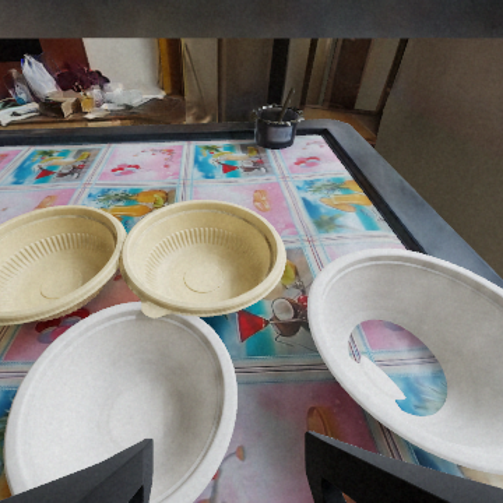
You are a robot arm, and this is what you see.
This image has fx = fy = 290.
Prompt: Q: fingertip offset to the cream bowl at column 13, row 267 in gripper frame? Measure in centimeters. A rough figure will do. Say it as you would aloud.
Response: Left: twenty-one centimetres, up: six centimetres, forward: twenty centimetres.

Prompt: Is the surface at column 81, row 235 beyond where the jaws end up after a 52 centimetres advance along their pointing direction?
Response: No.

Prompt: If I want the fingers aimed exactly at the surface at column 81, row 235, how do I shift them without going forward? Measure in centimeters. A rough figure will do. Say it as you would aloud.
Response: Left: fifteen centimetres, up: ten centimetres.

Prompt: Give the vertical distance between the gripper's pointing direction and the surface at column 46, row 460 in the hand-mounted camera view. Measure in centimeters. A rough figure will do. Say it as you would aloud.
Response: Down: five centimetres.

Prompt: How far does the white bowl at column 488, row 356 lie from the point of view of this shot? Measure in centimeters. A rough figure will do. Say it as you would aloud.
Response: Twenty-one centimetres.

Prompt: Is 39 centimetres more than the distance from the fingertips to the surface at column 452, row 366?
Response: Yes.

